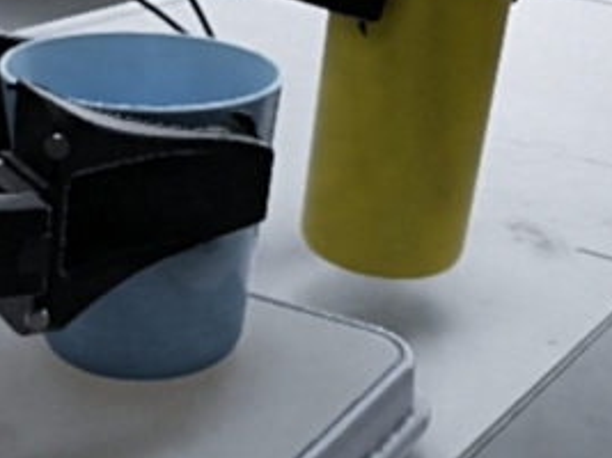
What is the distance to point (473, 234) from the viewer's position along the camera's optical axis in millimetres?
581

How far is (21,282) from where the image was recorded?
0.28 meters

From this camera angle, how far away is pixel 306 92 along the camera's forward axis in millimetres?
763

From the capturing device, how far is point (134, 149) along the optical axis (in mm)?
301

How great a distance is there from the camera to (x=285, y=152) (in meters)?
0.67

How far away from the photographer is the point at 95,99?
0.39 meters

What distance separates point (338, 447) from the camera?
346 millimetres

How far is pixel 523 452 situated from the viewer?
23.3cm

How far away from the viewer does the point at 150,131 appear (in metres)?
0.31

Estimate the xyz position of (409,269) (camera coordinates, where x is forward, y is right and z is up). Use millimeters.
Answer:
(469, 37, -14)
